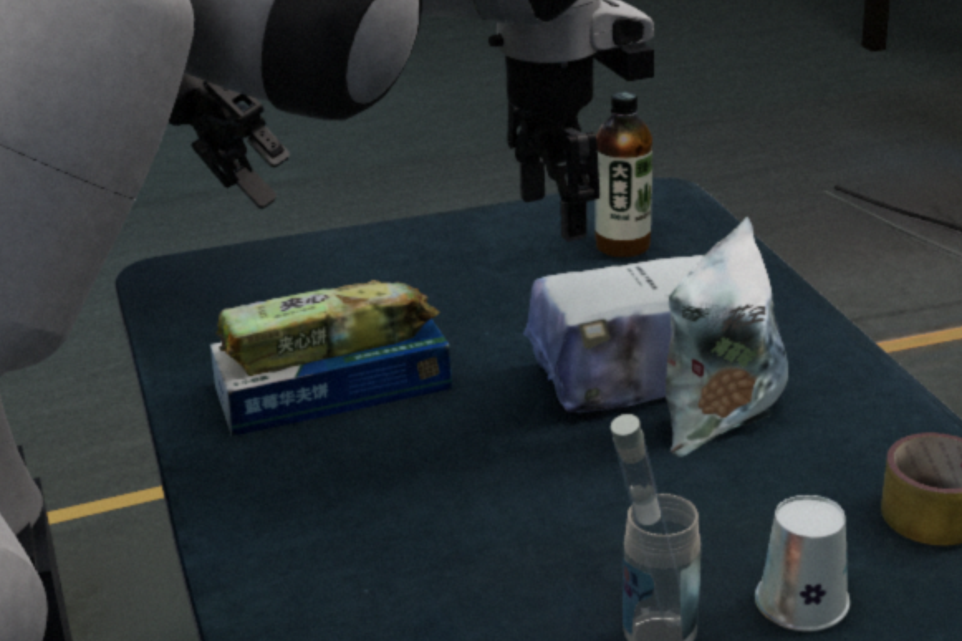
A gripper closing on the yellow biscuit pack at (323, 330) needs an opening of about 7 cm.
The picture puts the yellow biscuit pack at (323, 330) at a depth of 138 cm.
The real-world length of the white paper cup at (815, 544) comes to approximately 10 cm.
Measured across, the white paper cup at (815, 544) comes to 6 cm.
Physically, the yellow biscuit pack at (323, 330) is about 20 cm in length.
